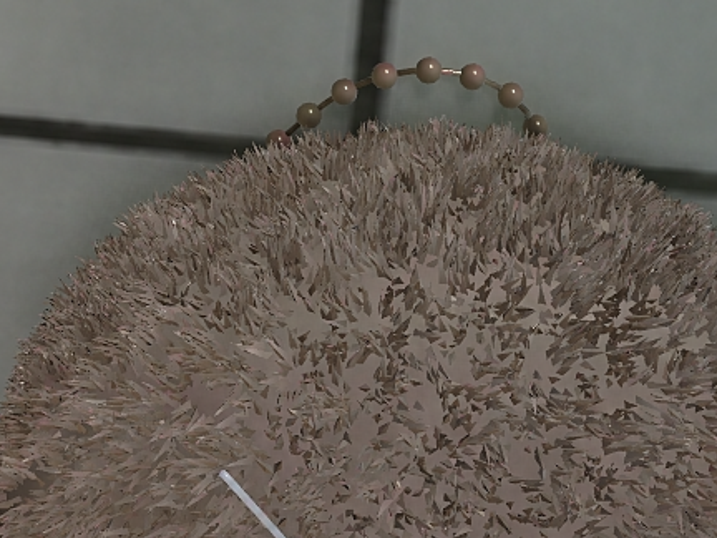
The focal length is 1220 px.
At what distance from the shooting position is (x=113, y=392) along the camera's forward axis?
9.1 centimetres

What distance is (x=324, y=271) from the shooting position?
8.7cm

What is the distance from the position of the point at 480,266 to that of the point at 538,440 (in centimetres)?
1.3

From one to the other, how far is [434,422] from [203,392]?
17mm

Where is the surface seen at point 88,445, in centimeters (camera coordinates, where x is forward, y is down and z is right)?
(9.1, 1.3, -2.0)

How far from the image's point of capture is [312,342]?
3.36 inches

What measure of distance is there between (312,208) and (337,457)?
0.071 feet

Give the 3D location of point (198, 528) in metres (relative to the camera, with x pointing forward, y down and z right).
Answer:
(0.086, 0.018, -0.011)

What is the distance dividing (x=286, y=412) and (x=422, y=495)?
11 mm

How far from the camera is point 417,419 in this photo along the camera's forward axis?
83mm

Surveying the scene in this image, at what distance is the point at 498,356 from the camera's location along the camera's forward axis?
0.085 meters

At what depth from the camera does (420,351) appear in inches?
3.34

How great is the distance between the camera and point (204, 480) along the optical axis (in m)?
0.084

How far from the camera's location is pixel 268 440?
0.275 ft
